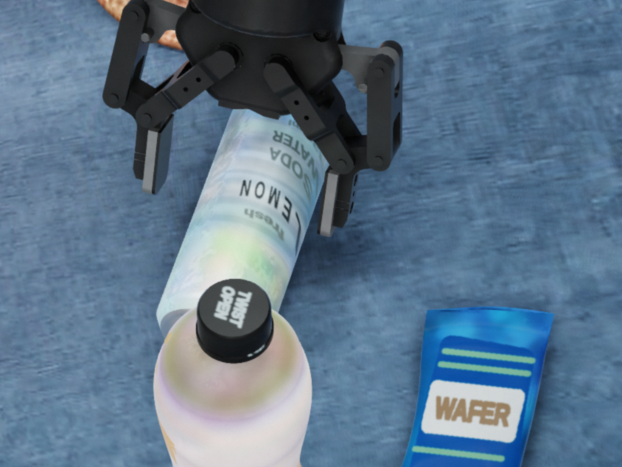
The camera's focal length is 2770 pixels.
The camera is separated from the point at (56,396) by 137 cm.
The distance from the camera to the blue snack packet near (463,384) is 134 cm.
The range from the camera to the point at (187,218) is 143 cm.
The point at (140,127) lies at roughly 138 cm from the camera.
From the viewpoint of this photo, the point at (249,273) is 134 cm away.
